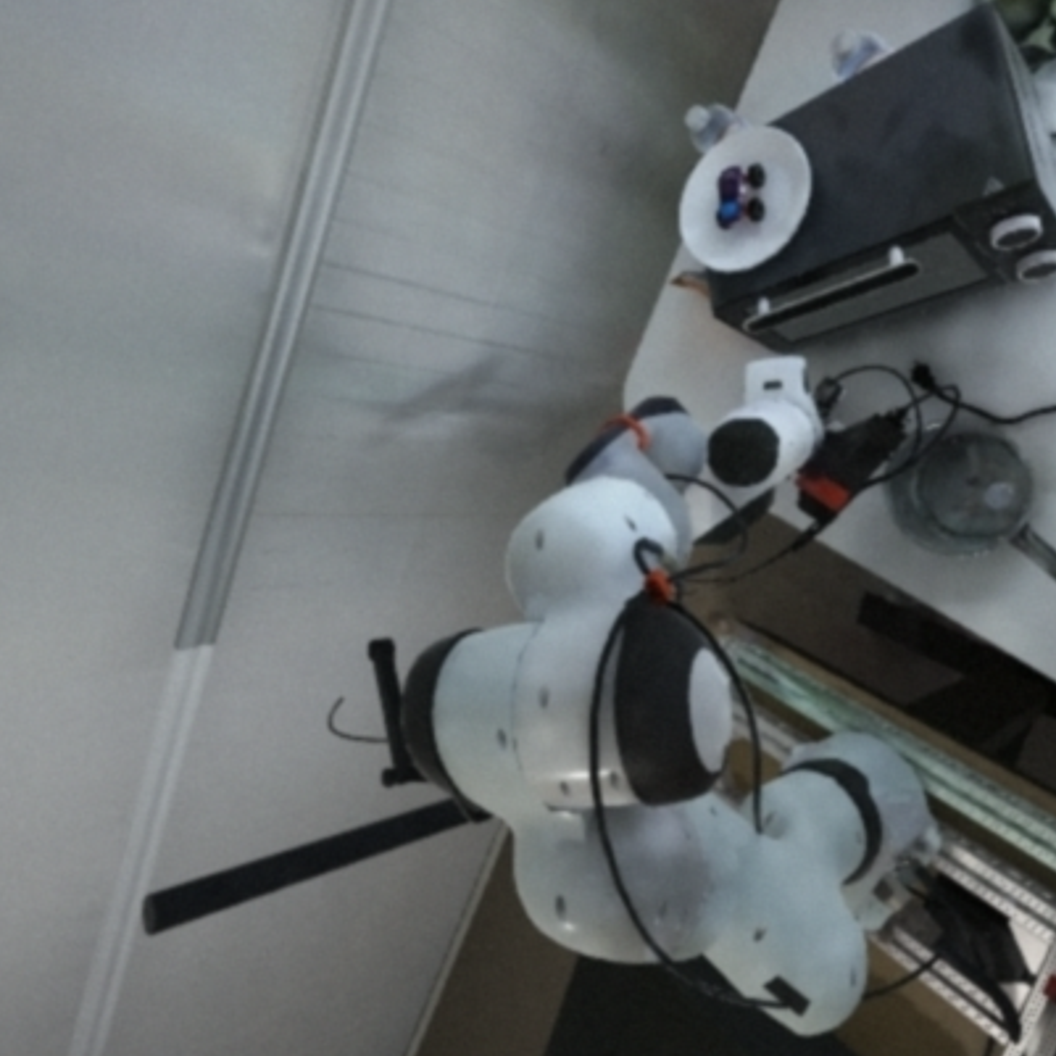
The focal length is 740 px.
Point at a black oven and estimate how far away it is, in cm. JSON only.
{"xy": [957, 114], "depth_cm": 73.7}
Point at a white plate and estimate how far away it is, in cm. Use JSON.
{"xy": [730, 256], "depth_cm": 89.8}
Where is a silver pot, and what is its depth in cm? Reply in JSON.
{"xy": [930, 509], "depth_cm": 91.0}
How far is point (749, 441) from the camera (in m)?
0.707
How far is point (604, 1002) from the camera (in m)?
1.092
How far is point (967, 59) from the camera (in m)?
0.735
